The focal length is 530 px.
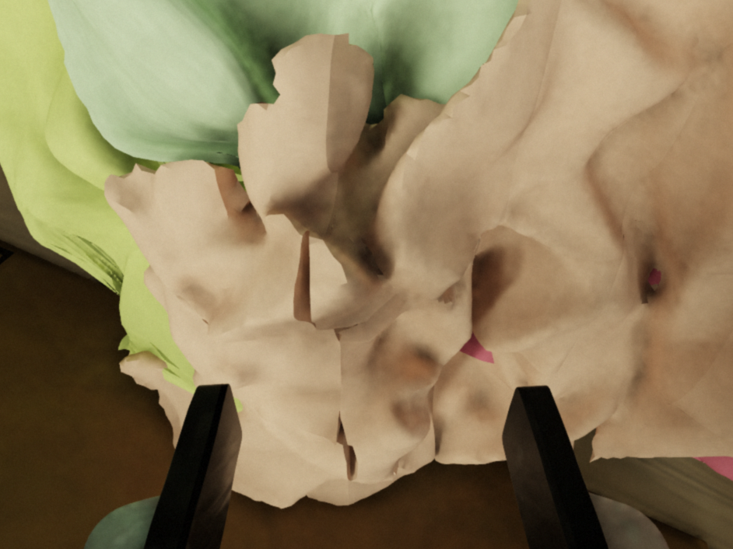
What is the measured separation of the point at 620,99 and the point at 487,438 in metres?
0.159

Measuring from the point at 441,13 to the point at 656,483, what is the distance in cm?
26.5

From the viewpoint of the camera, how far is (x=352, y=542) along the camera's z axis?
0.772 feet

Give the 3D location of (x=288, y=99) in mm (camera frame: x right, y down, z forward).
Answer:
(-16, -36, 108)

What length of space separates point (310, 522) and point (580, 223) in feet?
0.573

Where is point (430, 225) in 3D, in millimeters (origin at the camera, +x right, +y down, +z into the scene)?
(15, -11, 123)

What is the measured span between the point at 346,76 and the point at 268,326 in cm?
5.7

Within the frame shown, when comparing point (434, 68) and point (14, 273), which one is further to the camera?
point (14, 273)

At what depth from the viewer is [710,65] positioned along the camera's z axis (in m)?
0.128

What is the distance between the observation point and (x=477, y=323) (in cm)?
19.9

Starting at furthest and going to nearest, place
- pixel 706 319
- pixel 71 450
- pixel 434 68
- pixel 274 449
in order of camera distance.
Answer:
pixel 71 450
pixel 274 449
pixel 706 319
pixel 434 68

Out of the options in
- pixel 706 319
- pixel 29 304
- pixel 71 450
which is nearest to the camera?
pixel 706 319

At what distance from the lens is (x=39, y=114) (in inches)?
7.73

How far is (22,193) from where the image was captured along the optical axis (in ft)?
0.653

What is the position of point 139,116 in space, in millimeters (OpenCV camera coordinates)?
(-63, -44, 145)

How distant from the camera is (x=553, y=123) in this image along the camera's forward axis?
12.9cm

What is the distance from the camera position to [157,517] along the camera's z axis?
92mm

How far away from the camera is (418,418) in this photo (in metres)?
0.173

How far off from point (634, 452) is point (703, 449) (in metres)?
0.032

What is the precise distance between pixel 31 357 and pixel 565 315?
233 mm

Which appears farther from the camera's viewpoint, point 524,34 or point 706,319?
point 706,319

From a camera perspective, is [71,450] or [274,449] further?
[71,450]

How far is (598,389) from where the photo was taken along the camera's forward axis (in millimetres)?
205
